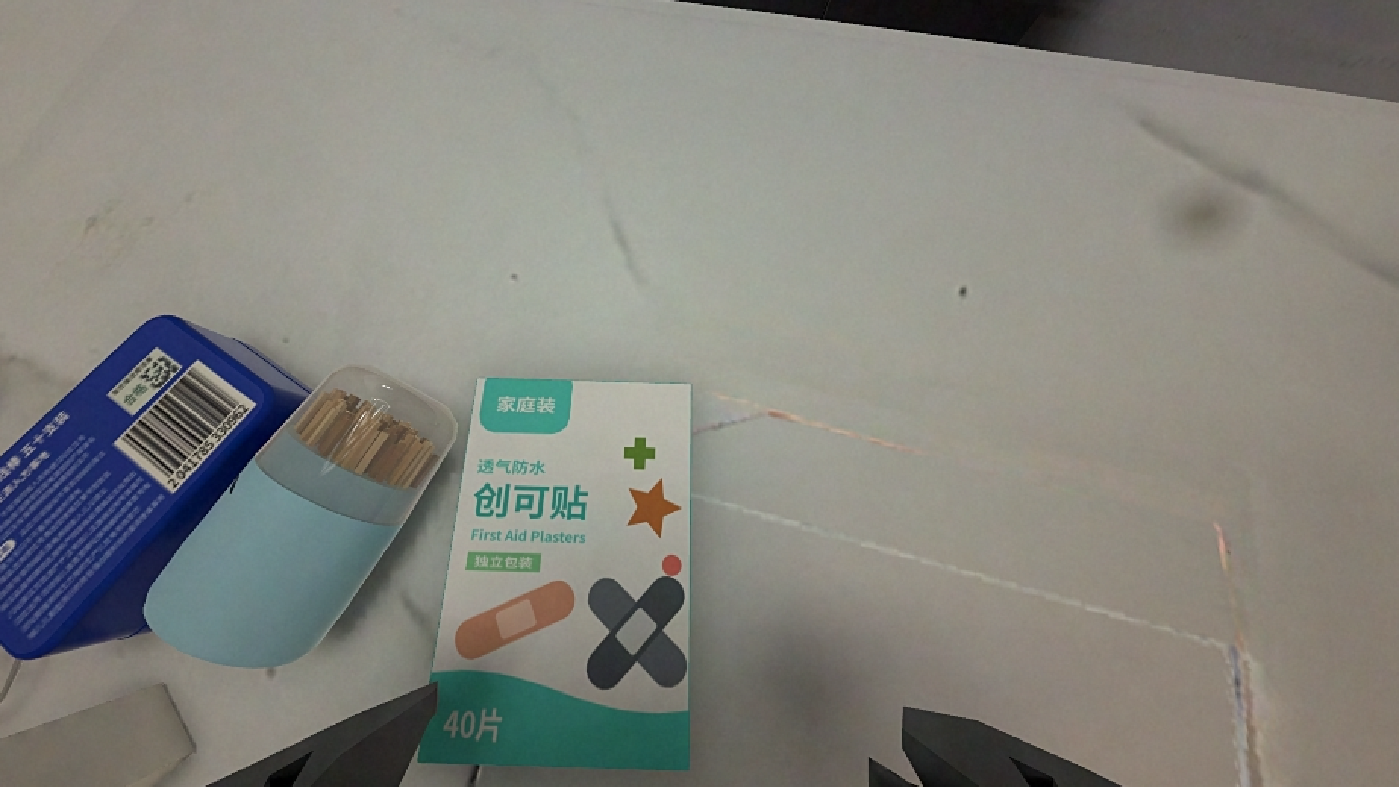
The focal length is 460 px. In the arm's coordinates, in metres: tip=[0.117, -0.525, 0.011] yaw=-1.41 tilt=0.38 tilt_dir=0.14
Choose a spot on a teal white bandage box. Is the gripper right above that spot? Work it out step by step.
Teal white bandage box: pixel (570, 599)
Spot straight below the gripper: (655, 661)
Offset right in the picture ~ -0.022 m
Offset up in the picture ~ 0.014 m
Picture right, in the arm's axes = (cos(yaw), sin(yaw)) = (cos(-1.41), sin(-1.41)) = (0.160, -0.987)
Picture up, in the arm's axes = (-sin(yaw), cos(yaw)) = (0.987, 0.160)
Move = offset right * picture right + offset up * picture up = -0.022 * (0.160, -0.987) + 0.014 * (0.987, 0.160) = (0.010, 0.024) m
Goal = tip + move = (0.117, -0.525) + (0.010, 0.024) = (0.127, -0.501) m
Length of the move = sqrt(0.010**2 + 0.024**2) = 0.026 m
Lined up (within 0.02 m)? 0.026 >= 0.02, so no
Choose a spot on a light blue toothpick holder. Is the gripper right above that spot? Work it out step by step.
Light blue toothpick holder: pixel (249, 554)
Spot straight below the gripper: (655, 661)
Offset right in the picture ~ -0.100 m
Offset up in the picture ~ 0.026 m
Picture right, in the arm's axes = (cos(yaw), sin(yaw)) = (cos(-1.41), sin(-1.41)) = (0.160, -0.987)
Picture up, in the arm's axes = (-sin(yaw), cos(yaw)) = (0.987, 0.160)
Move = offset right * picture right + offset up * picture up = -0.100 * (0.160, -0.987) + 0.026 * (0.987, 0.160) = (0.010, 0.103) m
Goal = tip + move = (0.117, -0.525) + (0.010, 0.103) = (0.127, -0.422) m
Length of the move = sqrt(0.010**2 + 0.103**2) = 0.103 m
Lined up (within 0.02 m)? 0.103 >= 0.02, so no
